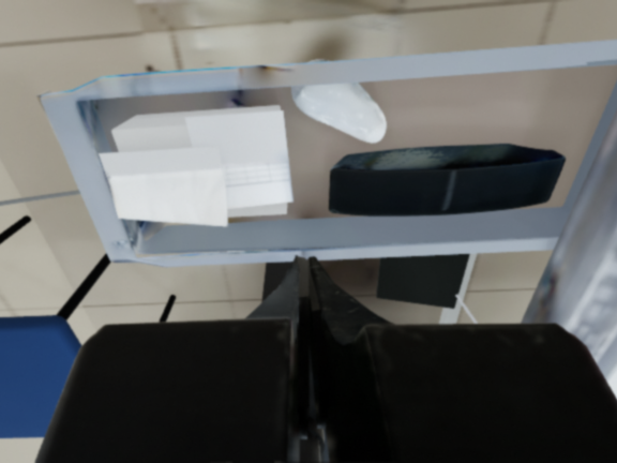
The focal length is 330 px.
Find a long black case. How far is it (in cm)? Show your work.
Pixel: (417, 183)
Endpoints: (329, 185), (560, 175)
Size in pixels = sqrt((560 - 329)^2 + (185 - 175)^2) = 231 px
True size ≈ 15.4 cm
Depth = focal length * true size / size in pixels = 330 * 15.4 / 231 = 22.0 cm
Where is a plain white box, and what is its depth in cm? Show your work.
Pixel: (163, 188)
Endpoints: (111, 193), (225, 185)
Size in pixels = sqrt((225 - 111)^2 + (193 - 185)^2) = 114 px
True size ≈ 6.9 cm
Depth = focal length * true size / size in pixels = 330 * 6.9 / 114 = 20.0 cm
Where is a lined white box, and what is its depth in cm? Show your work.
Pixel: (242, 140)
Endpoints: (234, 113), (244, 206)
Size in pixels = sqrt((244 - 234)^2 + (206 - 113)^2) = 94 px
True size ≈ 5.6 cm
Depth = focal length * true size / size in pixels = 330 * 5.6 / 94 = 19.7 cm
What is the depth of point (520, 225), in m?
0.23
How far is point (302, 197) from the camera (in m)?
0.25
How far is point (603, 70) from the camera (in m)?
0.20
